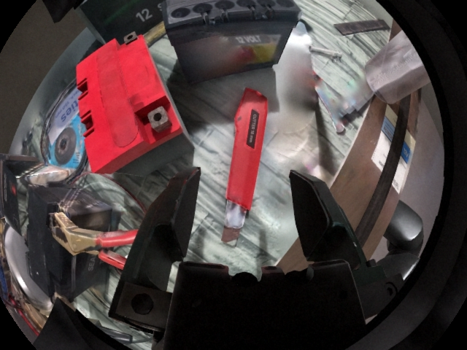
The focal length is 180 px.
To be in line with the dark metal bar, the fingertips should slide 20 cm right.
Relative to the end effector, the red battery located at (148, 95) falls on the left.
To bring the tool in line with pixel (206, 65), nudge it left.
